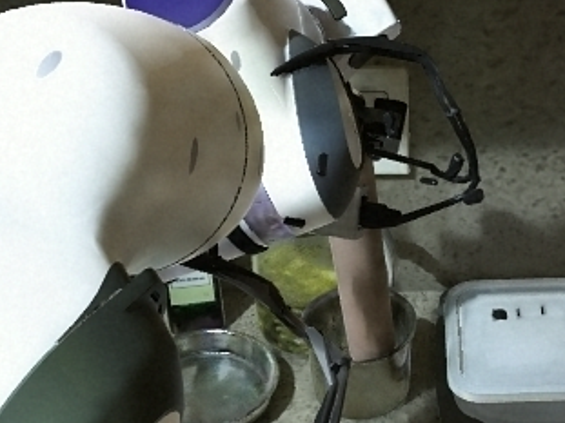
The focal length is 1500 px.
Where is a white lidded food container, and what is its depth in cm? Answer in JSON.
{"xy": [487, 362], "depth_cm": 140.2}
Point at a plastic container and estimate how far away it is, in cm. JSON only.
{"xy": [531, 420], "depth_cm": 134.8}
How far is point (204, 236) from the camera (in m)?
0.618
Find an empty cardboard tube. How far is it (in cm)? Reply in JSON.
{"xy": [360, 318], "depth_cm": 127.2}
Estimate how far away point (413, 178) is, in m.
1.403
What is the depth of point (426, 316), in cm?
146.4
